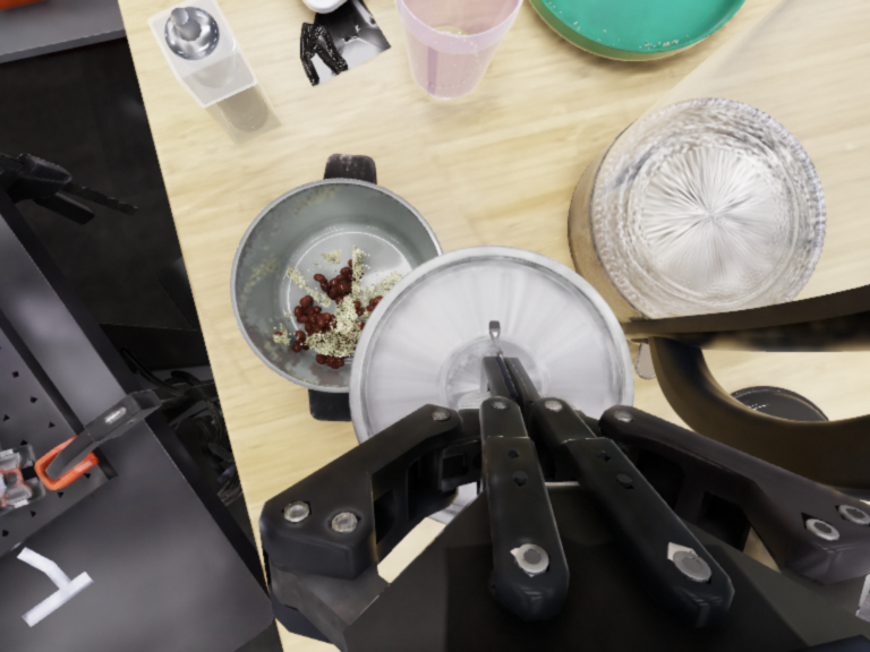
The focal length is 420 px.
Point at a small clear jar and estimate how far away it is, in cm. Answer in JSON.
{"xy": [177, 33], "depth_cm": 21.9}
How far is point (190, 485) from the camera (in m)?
0.36
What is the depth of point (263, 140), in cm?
30.2
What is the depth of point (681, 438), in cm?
10.8
